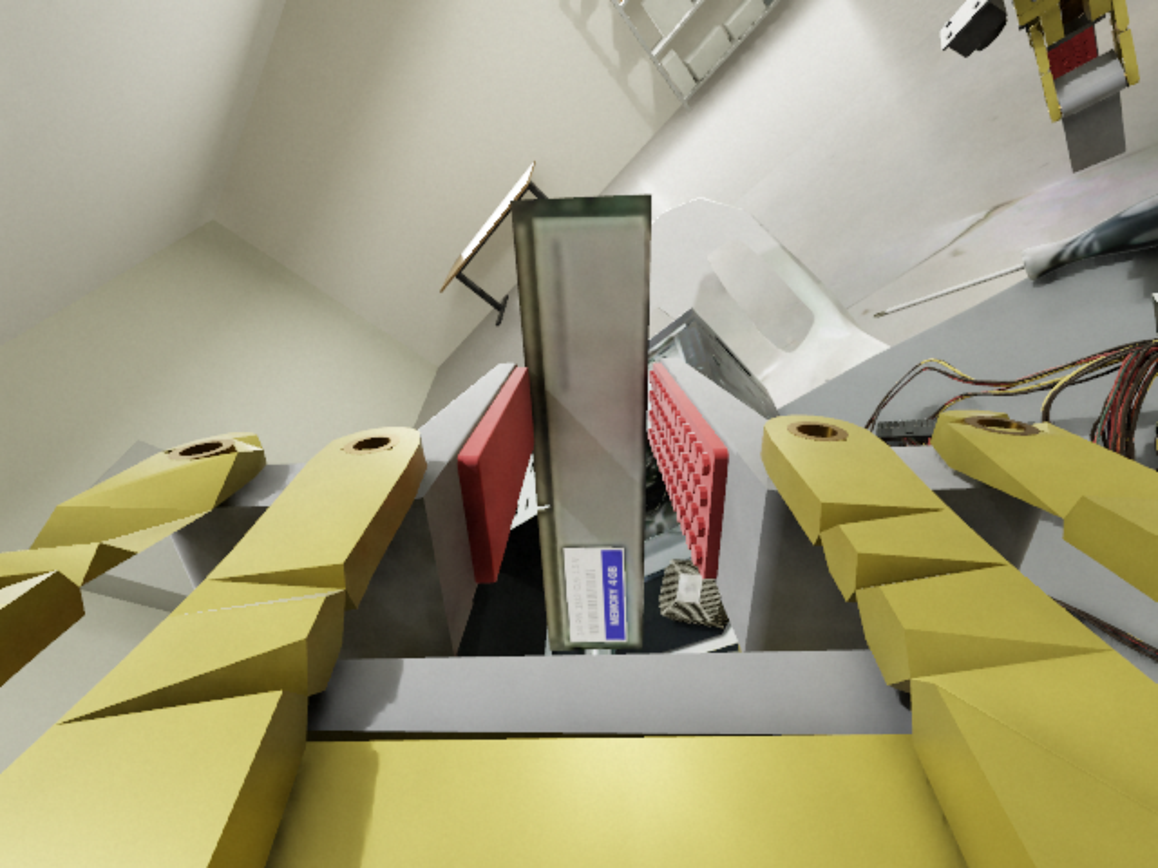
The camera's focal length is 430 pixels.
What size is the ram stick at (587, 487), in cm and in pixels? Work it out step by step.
Physical size ≈ 13.1 cm
Endpoints: (580, 197), (592, 648)
Size in pixels = √((592 − 580)² + (648 − 197)²) = 451 px
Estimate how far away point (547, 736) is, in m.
0.02
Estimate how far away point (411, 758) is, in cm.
2.2
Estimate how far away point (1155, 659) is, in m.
0.24
